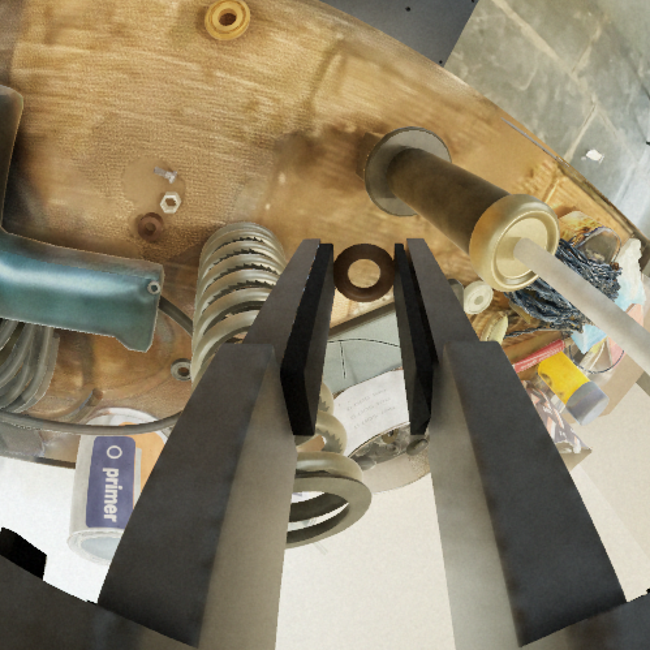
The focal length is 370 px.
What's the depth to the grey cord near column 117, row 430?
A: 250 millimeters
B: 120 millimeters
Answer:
A: 250 millimeters
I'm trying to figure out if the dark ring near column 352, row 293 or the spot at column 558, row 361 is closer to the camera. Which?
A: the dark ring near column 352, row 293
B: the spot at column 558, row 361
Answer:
A: the dark ring near column 352, row 293
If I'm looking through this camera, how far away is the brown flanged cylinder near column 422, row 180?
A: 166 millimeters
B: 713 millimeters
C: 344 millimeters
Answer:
A: 166 millimeters
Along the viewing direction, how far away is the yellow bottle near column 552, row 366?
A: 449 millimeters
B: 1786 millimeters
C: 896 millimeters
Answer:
A: 449 millimeters
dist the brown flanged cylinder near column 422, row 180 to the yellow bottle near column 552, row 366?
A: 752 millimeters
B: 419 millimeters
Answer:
B: 419 millimeters
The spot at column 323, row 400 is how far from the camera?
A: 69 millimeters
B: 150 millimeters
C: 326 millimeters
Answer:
B: 150 millimeters
